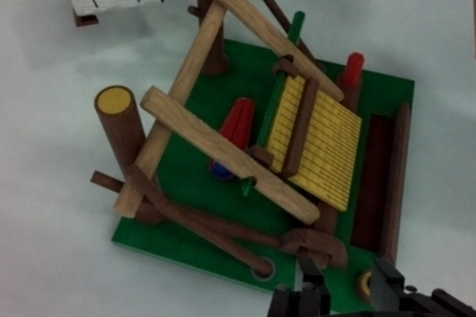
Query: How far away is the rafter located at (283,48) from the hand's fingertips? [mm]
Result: 234
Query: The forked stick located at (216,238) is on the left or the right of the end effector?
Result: left
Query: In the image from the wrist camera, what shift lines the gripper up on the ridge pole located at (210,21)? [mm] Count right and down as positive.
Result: -59, -132
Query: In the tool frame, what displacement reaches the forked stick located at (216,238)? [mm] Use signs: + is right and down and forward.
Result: -54, 26, 126
